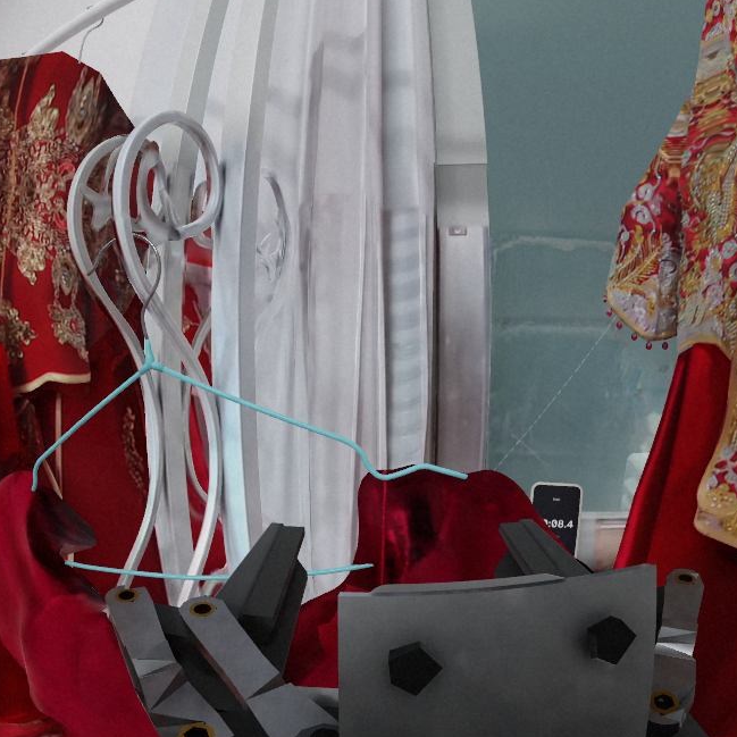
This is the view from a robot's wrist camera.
Query: Depth reading at the light blue wire @ x=150, y=359? Round it.
Result: 23 cm.
Query: For this image, determine the depth of the spot at pixel x=386, y=357. Round it.
Result: 52 cm.
Query: Is the gap between the camera and the spot at pixel x=261, y=56 smaller than 20 cm?
Result: No.
Query: Identify whichever of the spot at pixel x=440, y=239 and the spot at pixel x=474, y=552 lies farther from the camera.
Result: The spot at pixel x=440, y=239.
Query: How do the spot at pixel x=628, y=583 and the spot at pixel x=5, y=516 compare, which is closer to the camera?
Result: The spot at pixel x=628, y=583.
Query: The spot at pixel x=628, y=583 to the light blue wire @ x=150, y=359, how far? Round it.
Result: 25 cm.
Query: Roughly how far is the spot at pixel x=5, y=516 from the spot at pixel x=474, y=552 in the actual scene? Round it.
Result: 31 cm.
Query: In this picture, how far from the camera is the spot at pixel x=454, y=354? Round it.
Result: 59 cm.
